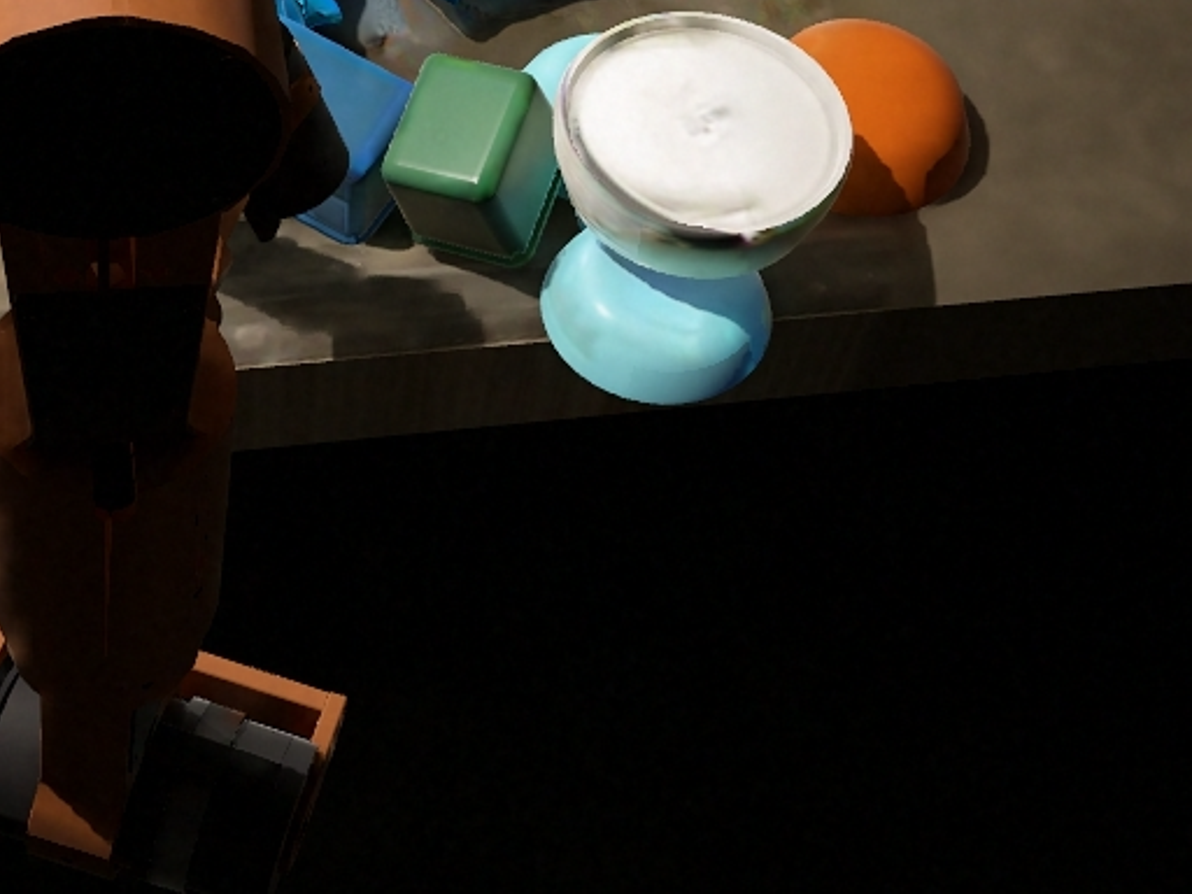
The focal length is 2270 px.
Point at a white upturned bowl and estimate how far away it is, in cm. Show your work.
Pixel: (699, 122)
Edge pixels: (554, 145), (853, 145)
Size in the image = 853 − 554 = 299 px
True size ≈ 14.0 cm
Depth = focal length × true size ÷ size in the image = 2270 × 14.0 ÷ 299 = 106.3 cm
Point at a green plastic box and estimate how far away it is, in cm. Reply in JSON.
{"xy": [466, 136], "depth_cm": 104.6}
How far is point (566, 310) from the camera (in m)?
1.061
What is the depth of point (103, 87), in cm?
44.8
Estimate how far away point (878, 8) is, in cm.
122.5
